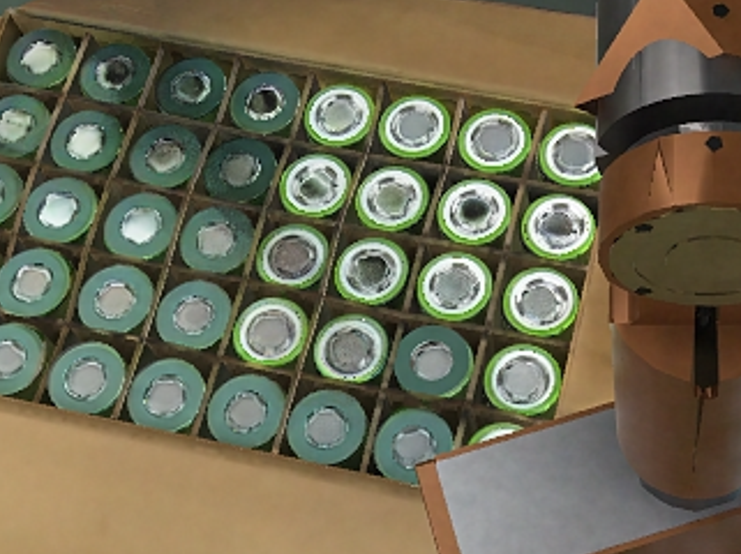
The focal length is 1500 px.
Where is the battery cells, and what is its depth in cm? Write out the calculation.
Location: (227, 165)
Opposite edges: (205, 161), (274, 176)
Size in pixels = sqrt((274 - 205)^2 + (176 - 161)^2) = 71 px
Physical size: about 3.3 cm
Depth = focal length * physical size / size in pixels = 1500 * 3.3 / 71 = 69.7 cm
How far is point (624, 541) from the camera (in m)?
0.417
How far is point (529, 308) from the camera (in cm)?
63.3
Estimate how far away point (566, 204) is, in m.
0.651
